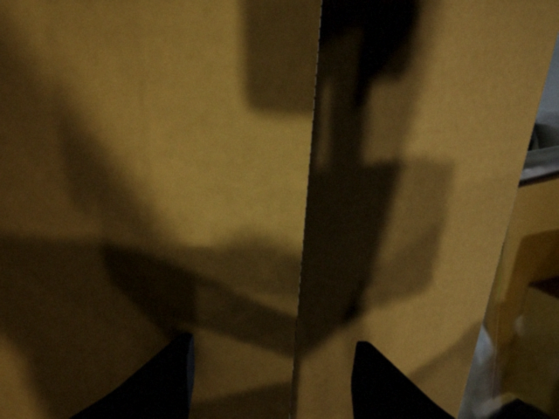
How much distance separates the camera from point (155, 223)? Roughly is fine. Roughly 10 centimeters.
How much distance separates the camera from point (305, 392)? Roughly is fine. Roughly 20 centimeters.
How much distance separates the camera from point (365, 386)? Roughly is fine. Roughly 10 centimeters.
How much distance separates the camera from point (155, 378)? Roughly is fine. Roughly 8 centimeters.
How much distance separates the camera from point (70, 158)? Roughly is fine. Roughly 10 centimeters.
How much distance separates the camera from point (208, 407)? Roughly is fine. Roughly 12 centimeters.
